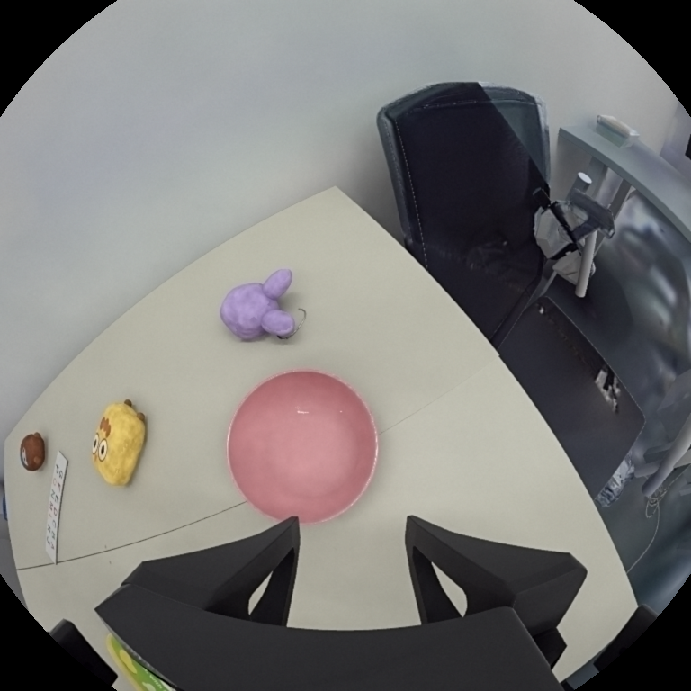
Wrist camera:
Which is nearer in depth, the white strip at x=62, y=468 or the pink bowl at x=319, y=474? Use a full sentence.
Between the pink bowl at x=319, y=474 and the white strip at x=62, y=468, the nearer to the camera turns out to be the pink bowl.

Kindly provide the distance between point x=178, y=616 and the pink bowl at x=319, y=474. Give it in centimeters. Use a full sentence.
From point x=178, y=616 to the pink bowl at x=319, y=474 it is 23.8 centimetres.

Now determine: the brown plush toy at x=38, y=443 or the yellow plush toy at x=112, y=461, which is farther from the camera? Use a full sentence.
Out of the brown plush toy at x=38, y=443 and the yellow plush toy at x=112, y=461, the one further from the camera is the brown plush toy.

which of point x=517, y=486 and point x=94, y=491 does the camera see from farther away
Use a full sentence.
Seen from the camera, of point x=517, y=486 and point x=94, y=491 the further one is point x=94, y=491.

